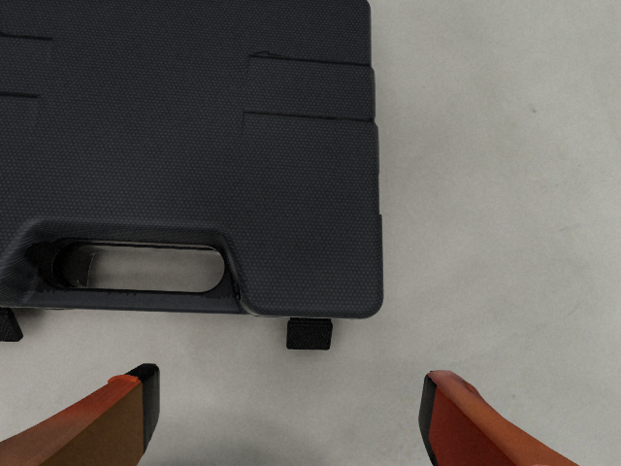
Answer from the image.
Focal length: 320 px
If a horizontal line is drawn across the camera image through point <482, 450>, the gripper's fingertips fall above it.
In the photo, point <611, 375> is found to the right of the gripper.
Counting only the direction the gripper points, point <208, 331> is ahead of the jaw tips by 0.100 m.
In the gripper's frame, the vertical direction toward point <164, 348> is down.
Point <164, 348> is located 0.134 m from the end effector's fingertips.
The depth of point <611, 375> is 0.222 m.
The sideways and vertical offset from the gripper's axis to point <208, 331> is 0.060 m left and 0.027 m down.
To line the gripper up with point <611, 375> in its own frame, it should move 0.218 m right and 0.063 m down.
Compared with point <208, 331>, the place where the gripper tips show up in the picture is lower.
